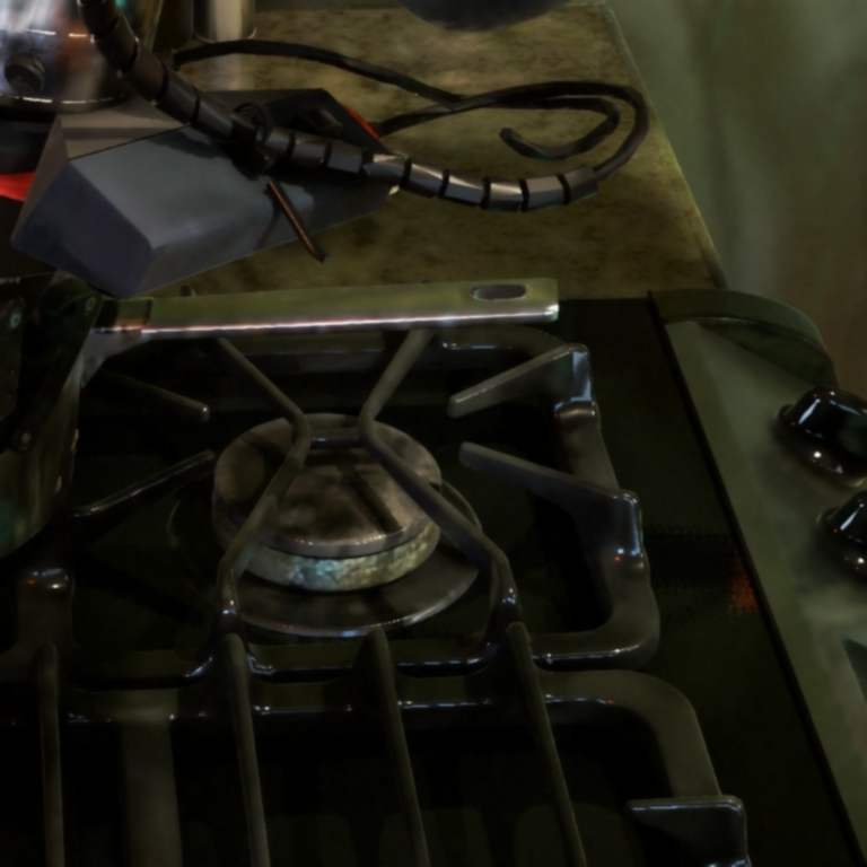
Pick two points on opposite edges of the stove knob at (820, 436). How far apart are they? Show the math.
Actual size ≈ 3.8 cm
Edge pixels: (820, 385), (820, 473)
Size in the image = 473 − 385 = 88 px
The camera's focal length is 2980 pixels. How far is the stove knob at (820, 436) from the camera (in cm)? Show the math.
Depth = focal length × actual size / size in the image = 2980 × 3.8 / 88 = 128.7 cm
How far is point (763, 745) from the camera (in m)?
1.088
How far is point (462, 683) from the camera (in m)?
1.066
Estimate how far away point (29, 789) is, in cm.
104.6
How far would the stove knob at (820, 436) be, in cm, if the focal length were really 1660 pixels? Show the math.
Depth = focal length × actual size / size in the image = 1660 × 3.8 / 88 = 71.7 cm
